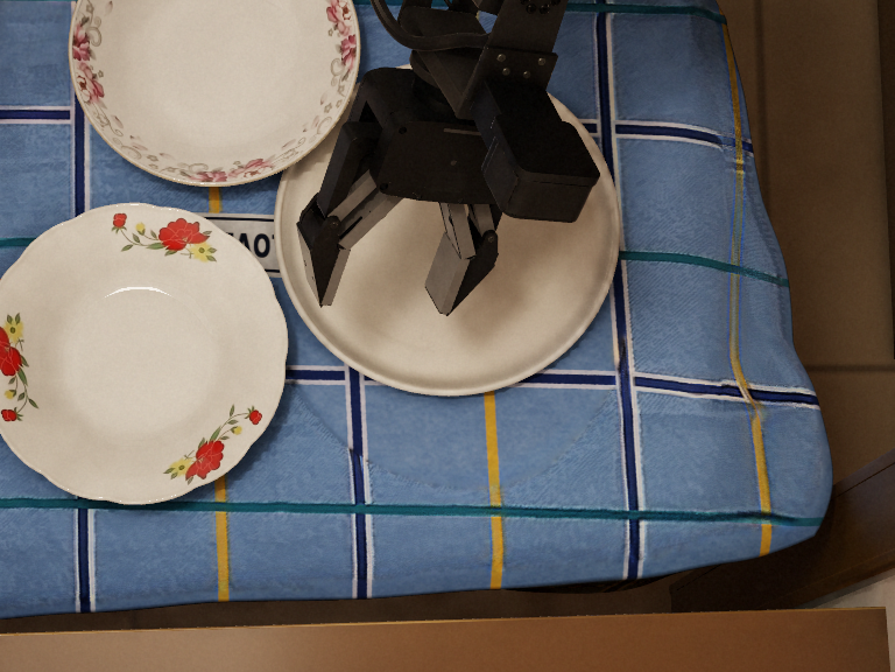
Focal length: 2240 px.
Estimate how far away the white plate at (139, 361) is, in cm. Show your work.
True size ≈ 18.0 cm
Edges: (143, 203), (143, 503)
Size in pixels = 503 − 203 = 300 px
Distance = focal length × true size / size in pixels = 2240 × 18.0 / 300 = 134.4 cm
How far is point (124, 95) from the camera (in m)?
1.36
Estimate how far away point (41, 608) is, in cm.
131.8
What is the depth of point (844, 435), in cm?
212.6
